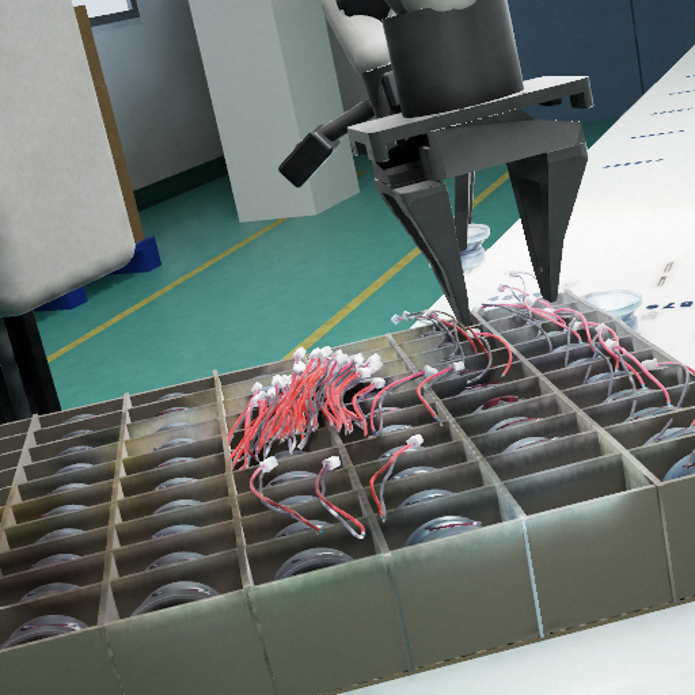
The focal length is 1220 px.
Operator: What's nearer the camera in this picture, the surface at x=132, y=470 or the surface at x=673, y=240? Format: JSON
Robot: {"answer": "surface at x=132, y=470"}
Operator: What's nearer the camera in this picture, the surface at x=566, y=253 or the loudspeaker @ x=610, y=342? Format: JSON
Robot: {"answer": "loudspeaker @ x=610, y=342"}
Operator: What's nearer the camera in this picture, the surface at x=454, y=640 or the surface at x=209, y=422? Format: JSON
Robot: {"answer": "surface at x=454, y=640"}
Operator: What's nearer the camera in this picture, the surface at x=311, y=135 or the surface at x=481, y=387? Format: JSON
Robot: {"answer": "surface at x=481, y=387"}
